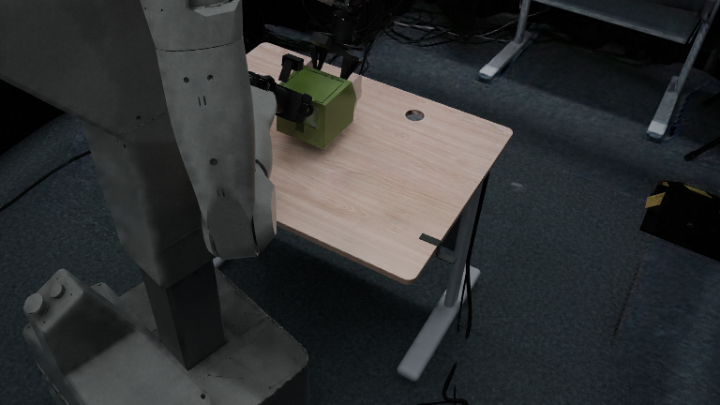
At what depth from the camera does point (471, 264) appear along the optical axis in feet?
7.401

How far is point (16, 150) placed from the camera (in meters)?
2.587

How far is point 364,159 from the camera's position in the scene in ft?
5.486

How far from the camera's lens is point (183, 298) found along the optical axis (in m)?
1.486

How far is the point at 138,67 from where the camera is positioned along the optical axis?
3.454ft

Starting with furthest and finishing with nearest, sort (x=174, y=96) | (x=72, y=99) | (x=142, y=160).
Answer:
(x=142, y=160) > (x=72, y=99) > (x=174, y=96)

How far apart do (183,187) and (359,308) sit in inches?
38.37

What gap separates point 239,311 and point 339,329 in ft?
1.265

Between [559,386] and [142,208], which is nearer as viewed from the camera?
[142,208]

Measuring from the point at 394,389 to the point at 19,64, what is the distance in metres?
1.343

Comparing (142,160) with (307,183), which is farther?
(307,183)

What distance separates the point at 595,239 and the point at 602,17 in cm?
109.8

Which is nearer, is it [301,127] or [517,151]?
[301,127]

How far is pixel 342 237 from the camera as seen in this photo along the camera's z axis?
1.482m

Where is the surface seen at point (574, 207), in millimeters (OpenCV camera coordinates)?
(775, 19, 2472)

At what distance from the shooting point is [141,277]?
7.105 ft

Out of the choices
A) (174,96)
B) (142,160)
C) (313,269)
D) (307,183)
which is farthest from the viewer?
(313,269)

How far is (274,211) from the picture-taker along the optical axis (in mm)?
1070

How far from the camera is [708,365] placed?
2.007m

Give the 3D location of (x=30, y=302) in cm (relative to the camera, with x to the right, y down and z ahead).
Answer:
(-61.1, 18.5, 126.7)

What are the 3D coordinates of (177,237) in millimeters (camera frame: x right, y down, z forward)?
(-353, 68, 1322)

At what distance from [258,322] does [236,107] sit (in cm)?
96.8

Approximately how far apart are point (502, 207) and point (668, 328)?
0.674 m
